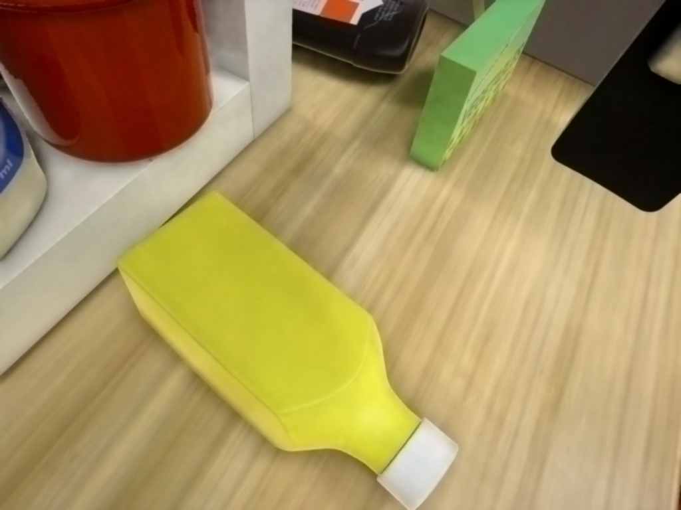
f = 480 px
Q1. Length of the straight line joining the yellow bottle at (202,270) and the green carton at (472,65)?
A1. 151 millimeters

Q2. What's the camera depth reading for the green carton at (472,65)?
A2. 218 millimeters

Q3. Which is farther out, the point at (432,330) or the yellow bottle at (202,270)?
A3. The point at (432,330)

